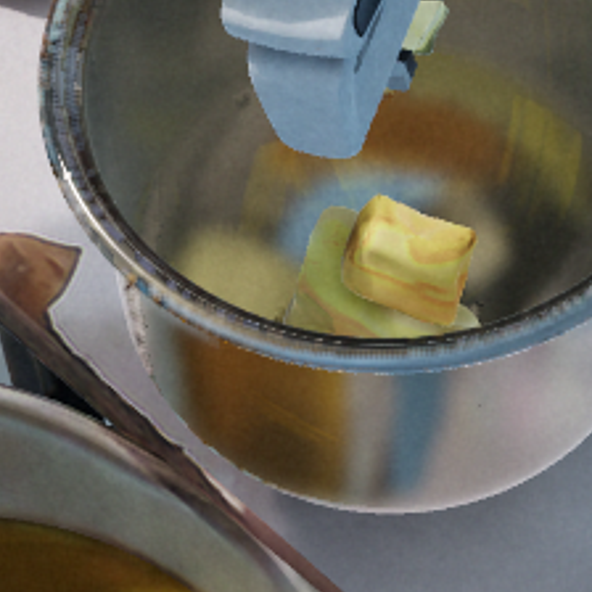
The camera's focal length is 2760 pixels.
The yellow food chunk at (392,262) lies at a distance from the surface at (241,492) of about 0.17 metres.
Of the surface at (379,46) and the surface at (241,492), the lower depth value goes to the surface at (379,46).
The surface at (543,33) and the surface at (133,204) sit about 0.25 metres from each other.
The straight-line distance between the surface at (492,146) and the surface at (157,418) is 0.26 metres.
